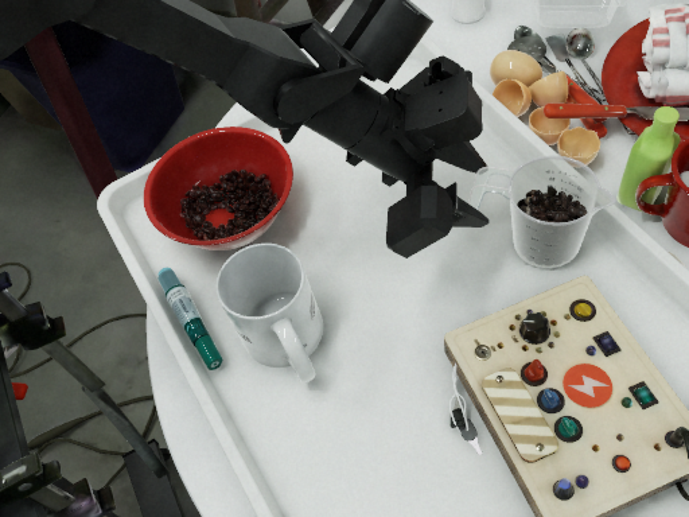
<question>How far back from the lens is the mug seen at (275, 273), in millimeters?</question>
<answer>727 mm</answer>
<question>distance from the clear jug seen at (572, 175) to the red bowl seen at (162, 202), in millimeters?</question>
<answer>433 mm</answer>
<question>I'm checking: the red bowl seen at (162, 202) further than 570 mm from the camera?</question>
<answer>yes</answer>
